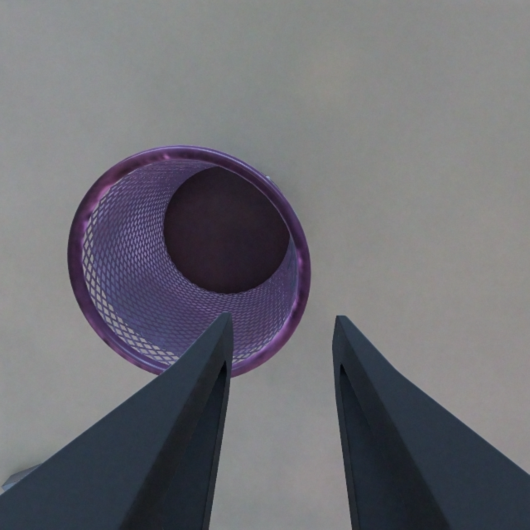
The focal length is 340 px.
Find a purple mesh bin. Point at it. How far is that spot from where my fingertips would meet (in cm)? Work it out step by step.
Where the fingertips would meet: pixel (283, 328), depth ≈ 11.1 cm
Purple mesh bin: pixel (150, 253), depth ≈ 19.5 cm
Ahead = object depth − fingertip depth = 19.5 − 11.1 = 8.4 cm
Right of the fingertips ≈ -7.1 cm
Down from the fingertips ≈ -2.7 cm
Straight-line distance = √(ahead² + right² + down²) = √(8.4² + (-7.1)² + (-2.7)²) = 11.3 cm
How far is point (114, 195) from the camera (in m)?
0.13
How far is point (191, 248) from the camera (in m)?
0.22
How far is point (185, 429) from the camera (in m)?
0.06
